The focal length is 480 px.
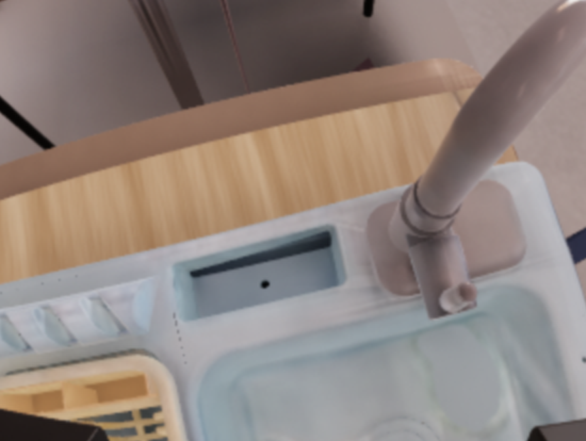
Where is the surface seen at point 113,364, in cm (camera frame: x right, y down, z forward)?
(-9.8, 7.8, 24.2)

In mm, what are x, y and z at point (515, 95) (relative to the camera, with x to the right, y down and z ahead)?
(59, -34, 116)

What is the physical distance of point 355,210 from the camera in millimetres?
268

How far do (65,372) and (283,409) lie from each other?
137mm

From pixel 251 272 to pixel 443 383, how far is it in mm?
144

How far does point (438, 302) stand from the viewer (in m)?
0.203

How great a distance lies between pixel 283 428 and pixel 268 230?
129 millimetres

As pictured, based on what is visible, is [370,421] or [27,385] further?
[370,421]

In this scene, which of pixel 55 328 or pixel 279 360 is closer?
pixel 55 328

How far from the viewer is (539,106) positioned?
11.8 centimetres

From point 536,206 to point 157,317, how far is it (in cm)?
22.9

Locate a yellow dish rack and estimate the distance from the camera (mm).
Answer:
[129, 385], 281 mm

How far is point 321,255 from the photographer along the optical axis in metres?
0.301

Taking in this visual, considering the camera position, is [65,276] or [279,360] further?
[279,360]

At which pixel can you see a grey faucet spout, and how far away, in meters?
(558,42), 0.111 meters

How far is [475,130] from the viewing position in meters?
0.127

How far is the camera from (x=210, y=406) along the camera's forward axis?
25.8 centimetres

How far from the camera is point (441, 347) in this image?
0.972 feet

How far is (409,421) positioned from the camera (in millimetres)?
286
